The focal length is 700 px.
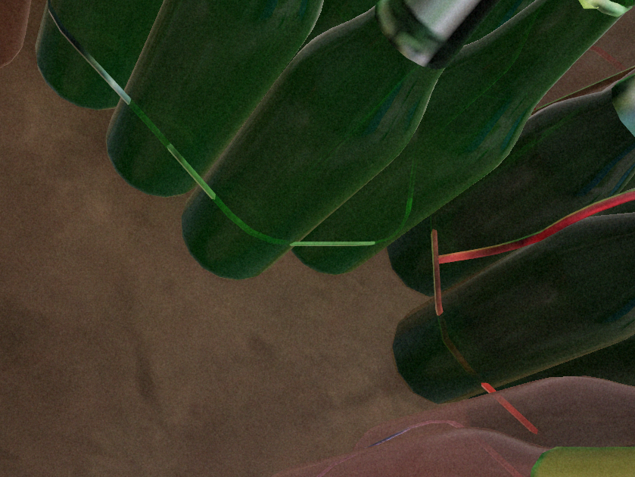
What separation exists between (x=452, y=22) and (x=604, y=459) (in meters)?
0.165

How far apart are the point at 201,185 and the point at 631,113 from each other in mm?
228

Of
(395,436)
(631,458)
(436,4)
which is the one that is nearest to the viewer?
(631,458)

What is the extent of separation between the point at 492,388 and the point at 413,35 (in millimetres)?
238

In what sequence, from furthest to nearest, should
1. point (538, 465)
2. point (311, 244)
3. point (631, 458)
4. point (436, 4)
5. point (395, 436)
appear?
1. point (311, 244)
2. point (395, 436)
3. point (436, 4)
4. point (538, 465)
5. point (631, 458)

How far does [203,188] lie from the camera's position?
0.392 meters

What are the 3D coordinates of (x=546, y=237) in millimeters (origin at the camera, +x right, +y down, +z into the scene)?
(124, -1, 381)

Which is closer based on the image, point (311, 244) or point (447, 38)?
point (447, 38)

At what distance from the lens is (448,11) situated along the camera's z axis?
0.268m

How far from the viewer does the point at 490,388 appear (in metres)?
0.429

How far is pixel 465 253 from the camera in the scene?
43.3cm

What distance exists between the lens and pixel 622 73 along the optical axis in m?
0.515

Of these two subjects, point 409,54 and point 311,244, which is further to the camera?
point 311,244

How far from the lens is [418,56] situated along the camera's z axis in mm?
284

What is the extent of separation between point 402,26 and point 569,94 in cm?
31.4

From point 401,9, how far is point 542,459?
6.90 inches

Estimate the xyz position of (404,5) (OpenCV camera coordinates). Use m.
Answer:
(0.034, -0.091, 0.277)

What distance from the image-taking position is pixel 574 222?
1.210ft

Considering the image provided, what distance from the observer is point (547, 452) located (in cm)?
23.8

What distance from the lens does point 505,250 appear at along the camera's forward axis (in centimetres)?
40.5

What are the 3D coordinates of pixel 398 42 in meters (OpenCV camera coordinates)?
(0.032, -0.079, 0.283)

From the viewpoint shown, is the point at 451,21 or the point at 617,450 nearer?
the point at 617,450
